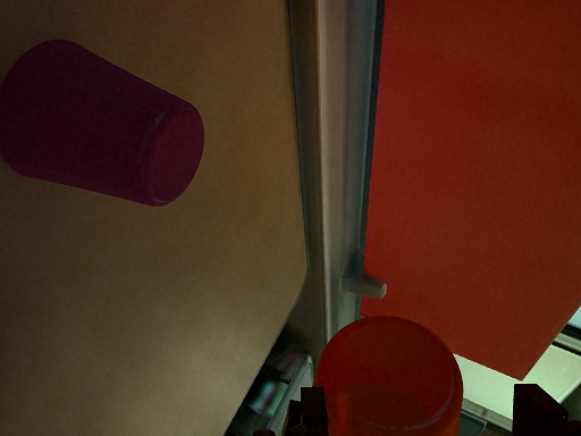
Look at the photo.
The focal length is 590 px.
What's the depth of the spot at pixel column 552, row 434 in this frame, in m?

0.164 meters

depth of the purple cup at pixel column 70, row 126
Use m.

0.273 meters

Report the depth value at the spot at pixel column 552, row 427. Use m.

0.164 meters

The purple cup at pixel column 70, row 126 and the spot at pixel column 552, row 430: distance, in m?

0.230 meters

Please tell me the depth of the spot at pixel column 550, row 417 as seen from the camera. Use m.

0.167 meters

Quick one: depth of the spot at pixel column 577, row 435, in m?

0.156 meters

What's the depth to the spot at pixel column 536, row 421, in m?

0.173 meters

